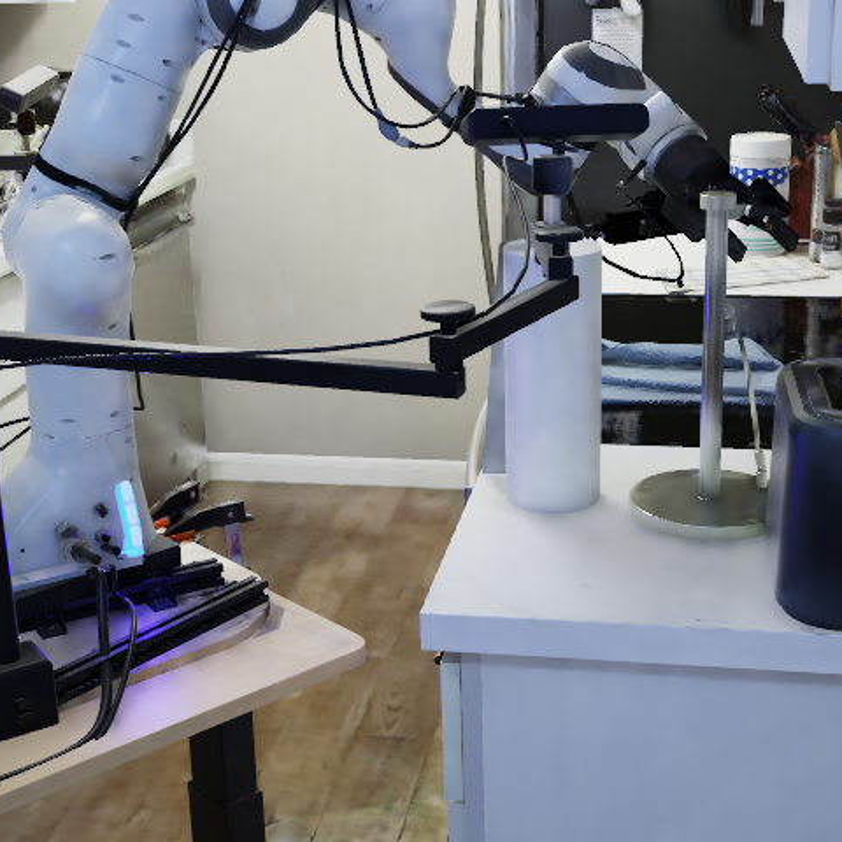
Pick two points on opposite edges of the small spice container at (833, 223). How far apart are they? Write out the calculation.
Real size ≈ 12.5 cm
Edge pixels: (832, 270), (835, 198)
Apparent size = √((835 - 832)² + (270 - 198)²) = 72 px
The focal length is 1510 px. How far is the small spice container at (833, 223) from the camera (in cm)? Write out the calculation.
Depth = focal length · real size / apparent size = 1510 · 12.5 / 72 = 262.2 cm
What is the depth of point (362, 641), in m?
1.563
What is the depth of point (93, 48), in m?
1.529
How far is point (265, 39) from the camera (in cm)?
151.2
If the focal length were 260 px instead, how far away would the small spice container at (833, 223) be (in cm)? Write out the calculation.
Depth = focal length · real size / apparent size = 260 · 12.5 / 72 = 45.1 cm
